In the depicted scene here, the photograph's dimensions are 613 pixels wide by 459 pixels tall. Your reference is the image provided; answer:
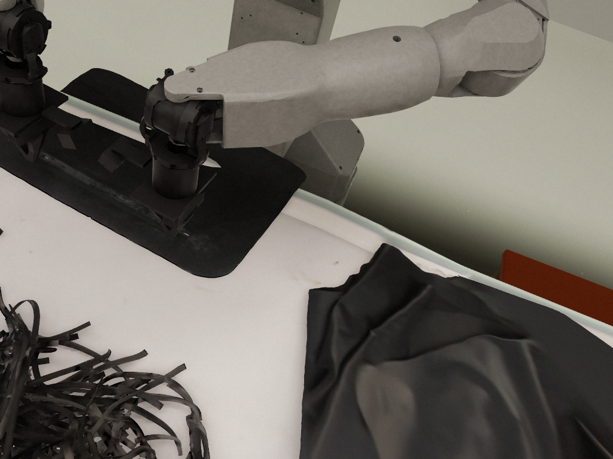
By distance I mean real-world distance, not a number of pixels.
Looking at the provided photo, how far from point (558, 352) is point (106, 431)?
60.1cm

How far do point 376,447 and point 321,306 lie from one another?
0.679 feet

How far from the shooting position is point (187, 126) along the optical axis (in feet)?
2.118

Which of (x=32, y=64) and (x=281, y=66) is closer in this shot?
(x=281, y=66)

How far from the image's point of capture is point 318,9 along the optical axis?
1.118 m

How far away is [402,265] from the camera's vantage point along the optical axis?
2.936 feet

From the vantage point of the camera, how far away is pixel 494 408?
2.457 feet

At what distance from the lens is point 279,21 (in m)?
1.181

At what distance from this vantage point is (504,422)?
0.740 meters

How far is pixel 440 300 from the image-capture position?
0.871 m

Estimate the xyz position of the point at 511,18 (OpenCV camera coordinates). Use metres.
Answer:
(0.258, -0.267, 0.747)

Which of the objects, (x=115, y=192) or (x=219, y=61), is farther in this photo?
(x=115, y=192)

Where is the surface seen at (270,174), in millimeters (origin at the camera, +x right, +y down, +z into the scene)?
(-60, -92, 989)

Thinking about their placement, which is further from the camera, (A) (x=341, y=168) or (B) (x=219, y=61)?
(A) (x=341, y=168)

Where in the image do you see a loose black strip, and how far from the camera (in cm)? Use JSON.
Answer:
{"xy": [103, 367], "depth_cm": 70.6}

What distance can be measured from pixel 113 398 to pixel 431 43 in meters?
0.569

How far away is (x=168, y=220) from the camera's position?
2.457ft

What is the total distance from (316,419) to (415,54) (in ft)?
1.470
